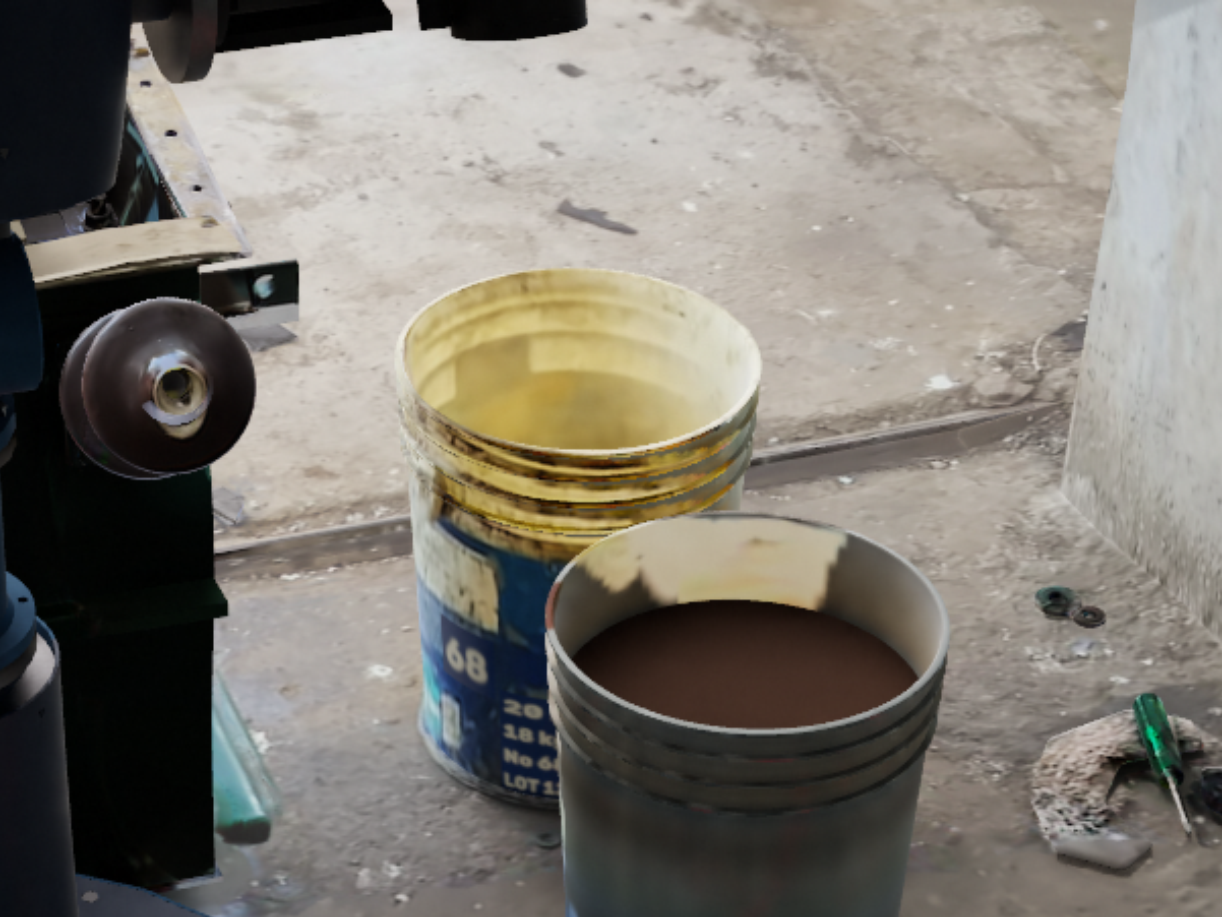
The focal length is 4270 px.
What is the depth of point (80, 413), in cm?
306.4
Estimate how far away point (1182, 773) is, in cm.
364.4
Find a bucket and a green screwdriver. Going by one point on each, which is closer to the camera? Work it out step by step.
Bucket: at (777, 773), depth: about 313.3 cm
Green screwdriver: at (1145, 706), depth: about 371.6 cm
Compare the depths: 313.3 < 371.6
Closer: bucket
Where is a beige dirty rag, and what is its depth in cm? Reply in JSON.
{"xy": [1103, 747], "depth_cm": 369.3}
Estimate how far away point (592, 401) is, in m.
3.733
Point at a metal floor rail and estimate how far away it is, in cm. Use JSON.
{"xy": [785, 474], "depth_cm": 409.3}
